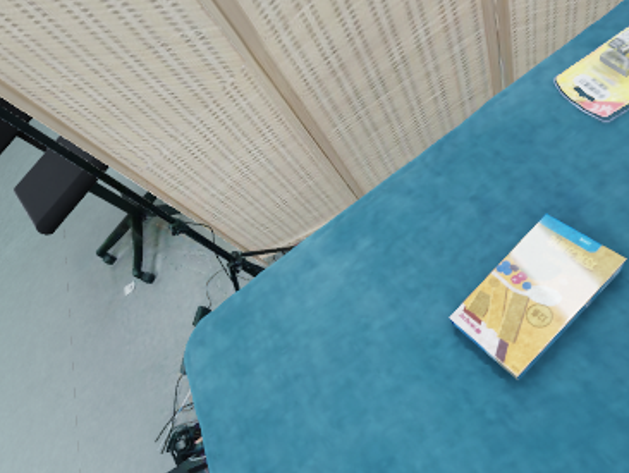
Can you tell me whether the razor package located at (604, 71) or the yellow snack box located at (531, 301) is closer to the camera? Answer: Weighing the razor package located at (604, 71) against the yellow snack box located at (531, 301) for camera distance, the nearer is the yellow snack box.
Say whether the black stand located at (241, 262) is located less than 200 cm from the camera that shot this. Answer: Yep
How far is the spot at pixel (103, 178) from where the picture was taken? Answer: Judging by eye, the spot at pixel (103, 178) is 83.2 cm from the camera.
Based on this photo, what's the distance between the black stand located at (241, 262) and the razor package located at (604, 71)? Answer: Between the black stand located at (241, 262) and the razor package located at (604, 71), the distance is 90.2 cm.
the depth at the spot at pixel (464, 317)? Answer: In camera coordinates, the spot at pixel (464, 317) has a depth of 36.2 cm.
